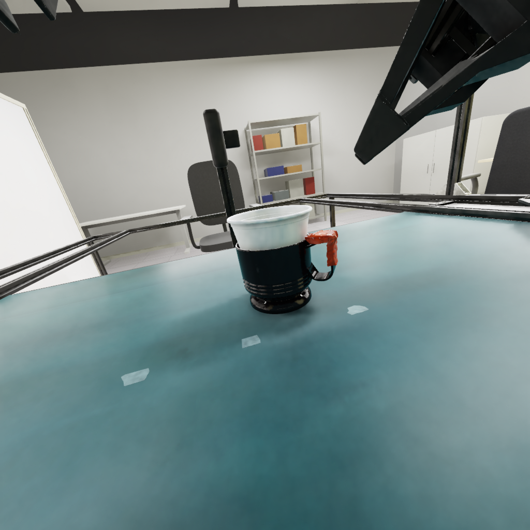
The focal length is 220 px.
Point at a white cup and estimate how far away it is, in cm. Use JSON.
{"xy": [290, 225], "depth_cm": 17.8}
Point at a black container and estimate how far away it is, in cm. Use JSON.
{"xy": [269, 293], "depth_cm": 19.8}
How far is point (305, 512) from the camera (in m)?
0.08
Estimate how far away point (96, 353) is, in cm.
19.5
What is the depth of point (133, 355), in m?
0.18
